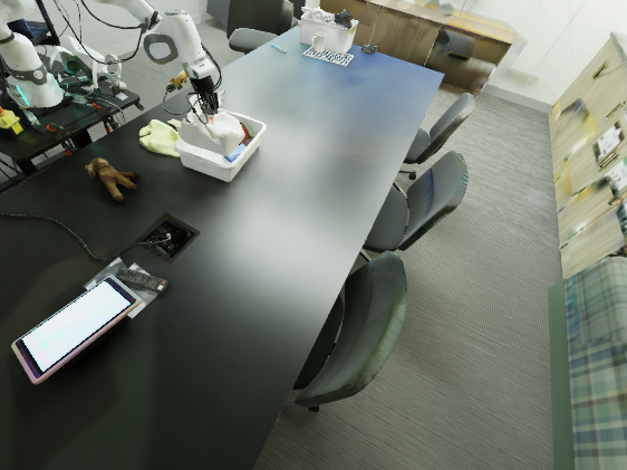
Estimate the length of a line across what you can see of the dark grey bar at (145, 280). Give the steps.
Actual size ≈ 16.4 cm
Edges: (117, 272), (166, 287)
Size in the image = √((166 - 117)² + (287 - 272)²) = 51 px
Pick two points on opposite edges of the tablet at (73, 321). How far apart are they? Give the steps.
Actual size ≈ 14.4 cm
Edges: (63, 307), (92, 349)
Size in the image = √((92 - 63)² + (349 - 307)²) = 51 px
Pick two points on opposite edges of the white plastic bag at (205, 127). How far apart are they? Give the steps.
Actual size ≈ 22.9 cm
Edges: (181, 119), (241, 139)
Size in the image = √((241 - 181)² + (139 - 119)²) = 63 px
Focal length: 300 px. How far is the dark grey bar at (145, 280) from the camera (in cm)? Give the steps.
Distance = focal length · actual size / size in the image = 300 · 16.4 / 51 = 96.5 cm
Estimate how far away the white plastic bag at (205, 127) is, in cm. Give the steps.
Distance = focal length · actual size / size in the image = 300 · 22.9 / 63 = 109.0 cm
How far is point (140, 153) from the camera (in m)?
1.304
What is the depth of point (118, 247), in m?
1.012
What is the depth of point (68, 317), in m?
0.806
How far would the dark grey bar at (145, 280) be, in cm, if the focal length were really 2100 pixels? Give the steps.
Distance = focal length · actual size / size in the image = 2100 · 16.4 / 51 = 675.3 cm
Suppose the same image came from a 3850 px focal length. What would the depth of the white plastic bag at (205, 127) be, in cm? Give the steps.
Distance = focal length · actual size / size in the image = 3850 · 22.9 / 63 = 1399.4 cm
